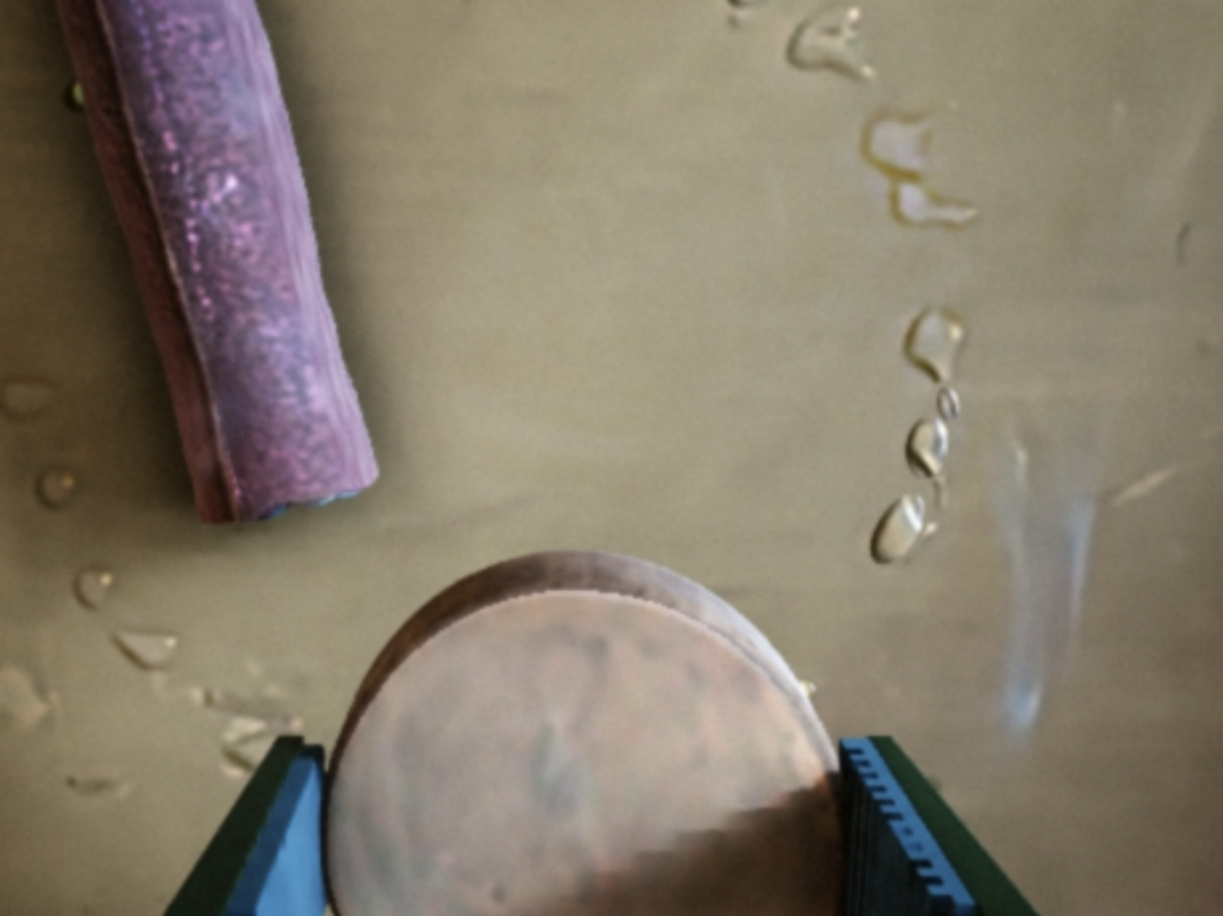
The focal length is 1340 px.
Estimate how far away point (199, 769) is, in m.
0.259
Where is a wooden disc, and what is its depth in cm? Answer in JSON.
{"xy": [541, 840], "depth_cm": 17.7}
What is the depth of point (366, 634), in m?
0.256
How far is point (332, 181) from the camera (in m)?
0.243
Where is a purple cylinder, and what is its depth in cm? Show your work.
Pixel: (202, 136)
Endpoints: (124, 231), (304, 181)
Apparent size = √((304 - 124)² + (231 - 181)²) = 187 px
True size ≈ 3.1 cm
Distance from the camera = focal length × true size / apparent size = 1340 × 3.1 / 187 = 22.2 cm
